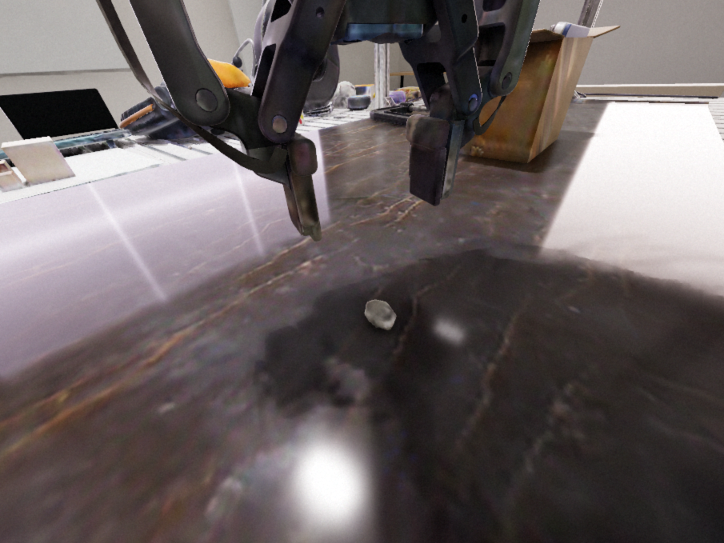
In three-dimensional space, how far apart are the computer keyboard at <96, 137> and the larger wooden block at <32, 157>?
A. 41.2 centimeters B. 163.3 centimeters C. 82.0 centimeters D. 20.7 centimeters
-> D
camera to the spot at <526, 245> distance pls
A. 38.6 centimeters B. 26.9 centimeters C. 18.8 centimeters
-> C
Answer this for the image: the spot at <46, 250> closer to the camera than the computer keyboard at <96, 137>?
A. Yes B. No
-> A
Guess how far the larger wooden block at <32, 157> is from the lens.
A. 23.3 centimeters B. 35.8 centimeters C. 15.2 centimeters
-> B
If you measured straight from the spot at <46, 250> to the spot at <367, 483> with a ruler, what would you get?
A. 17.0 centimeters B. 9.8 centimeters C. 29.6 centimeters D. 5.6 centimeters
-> C
